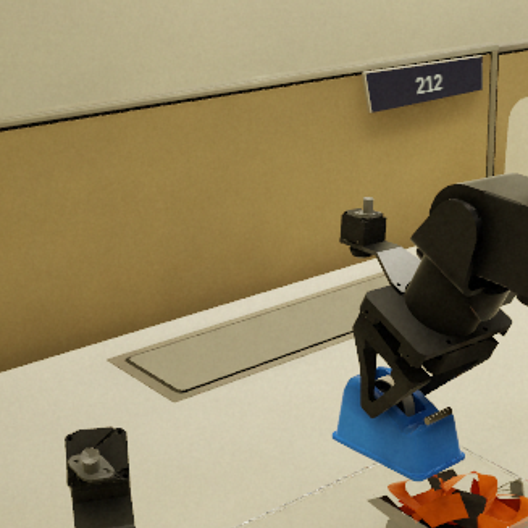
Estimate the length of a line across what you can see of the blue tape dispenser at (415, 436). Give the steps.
Actual span: about 10.3 cm
Opposite edges: (342, 398), (462, 460)
Span in the image = sqrt((462 - 342)^2 + (460 - 398)^2) = 135 px
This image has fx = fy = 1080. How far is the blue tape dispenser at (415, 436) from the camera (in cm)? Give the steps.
Distance from the camera = focal length * actual span / span in the image = 1080 * 10.3 / 135 = 82.4 cm
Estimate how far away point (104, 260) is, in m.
1.262
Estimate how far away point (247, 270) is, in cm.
141.1
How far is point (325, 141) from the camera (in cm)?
143.6
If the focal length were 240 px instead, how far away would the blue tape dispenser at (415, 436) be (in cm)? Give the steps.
Distance from the camera = focal length * actual span / span in the image = 240 * 10.3 / 135 = 18.3 cm
